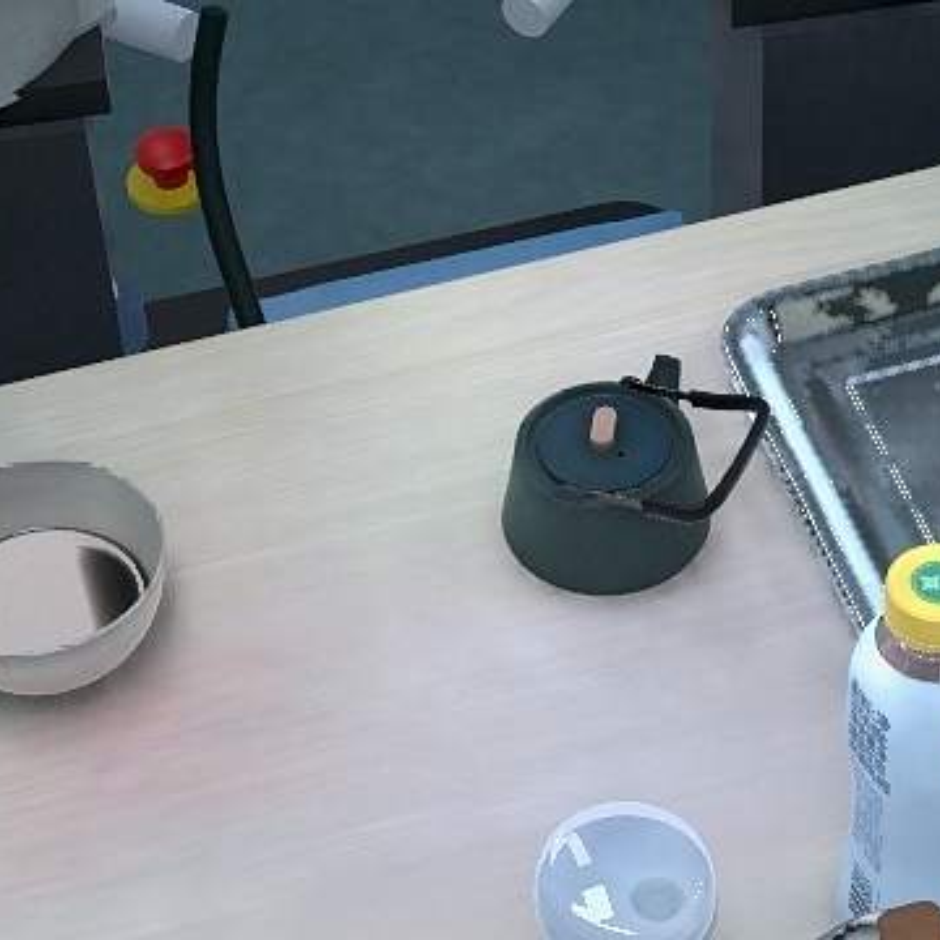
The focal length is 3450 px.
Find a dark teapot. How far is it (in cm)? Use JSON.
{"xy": [591, 526], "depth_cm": 153.4}
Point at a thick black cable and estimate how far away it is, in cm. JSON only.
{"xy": [215, 207], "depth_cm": 184.5}
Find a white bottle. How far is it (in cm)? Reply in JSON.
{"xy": [904, 724], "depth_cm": 129.5}
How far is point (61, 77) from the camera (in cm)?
179.1
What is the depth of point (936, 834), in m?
1.34
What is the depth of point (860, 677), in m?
1.30
